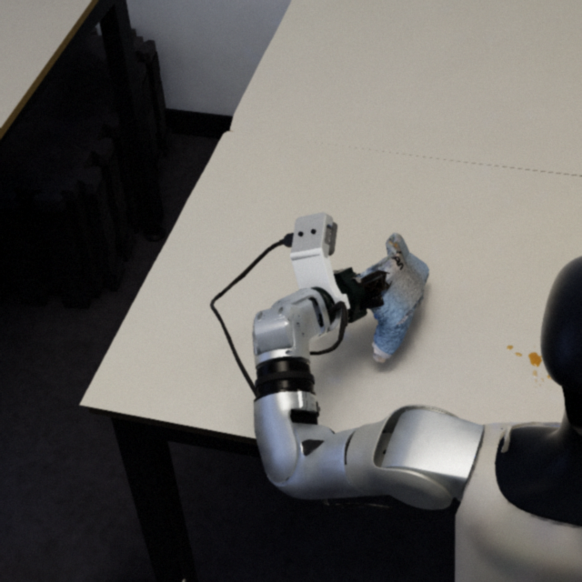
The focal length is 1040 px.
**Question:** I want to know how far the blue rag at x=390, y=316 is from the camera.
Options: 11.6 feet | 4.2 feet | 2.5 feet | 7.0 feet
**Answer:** 4.2 feet

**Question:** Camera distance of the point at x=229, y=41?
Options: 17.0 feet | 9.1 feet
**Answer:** 9.1 feet

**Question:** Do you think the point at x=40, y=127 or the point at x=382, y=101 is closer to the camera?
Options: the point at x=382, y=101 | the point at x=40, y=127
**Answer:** the point at x=382, y=101

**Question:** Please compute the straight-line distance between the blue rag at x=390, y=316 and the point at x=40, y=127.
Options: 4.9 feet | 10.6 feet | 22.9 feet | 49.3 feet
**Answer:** 4.9 feet

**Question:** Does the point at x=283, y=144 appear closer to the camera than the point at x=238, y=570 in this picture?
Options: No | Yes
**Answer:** Yes

